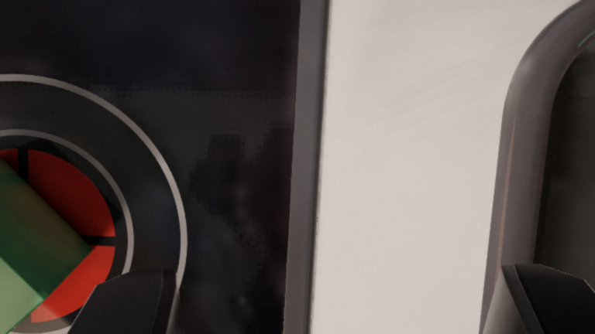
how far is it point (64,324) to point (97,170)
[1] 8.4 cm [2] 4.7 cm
[2] 4.7 cm
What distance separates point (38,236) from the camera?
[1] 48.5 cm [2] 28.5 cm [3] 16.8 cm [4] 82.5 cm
[3] 16.8 cm
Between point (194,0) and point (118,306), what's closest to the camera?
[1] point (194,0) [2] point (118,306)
[2] point (118,306)
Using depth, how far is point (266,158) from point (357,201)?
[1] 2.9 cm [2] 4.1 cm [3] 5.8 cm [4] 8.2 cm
[1] 2.9 cm
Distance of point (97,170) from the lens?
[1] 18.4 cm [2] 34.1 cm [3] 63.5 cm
[1] 18.4 cm
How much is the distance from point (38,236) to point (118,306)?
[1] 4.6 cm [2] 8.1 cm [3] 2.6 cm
[2] 8.1 cm
